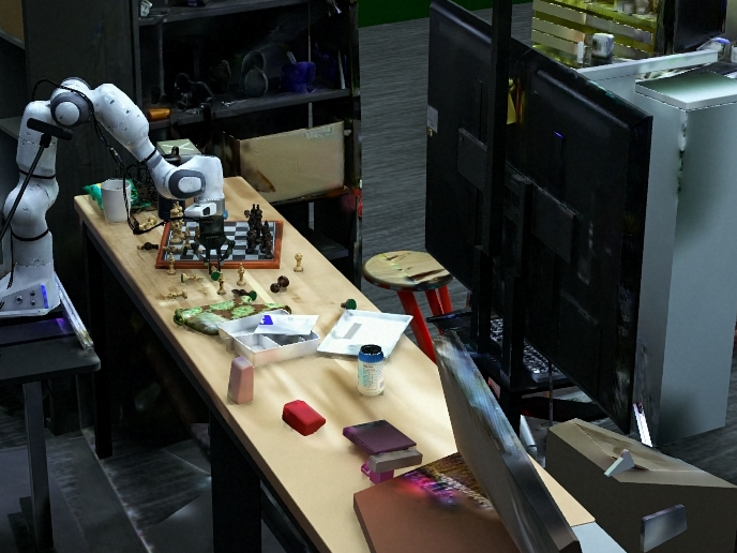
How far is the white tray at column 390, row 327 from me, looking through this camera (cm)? ~455 cm
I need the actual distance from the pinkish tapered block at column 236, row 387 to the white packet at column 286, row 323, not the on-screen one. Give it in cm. ~40 cm
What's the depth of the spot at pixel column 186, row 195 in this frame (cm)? ~477 cm
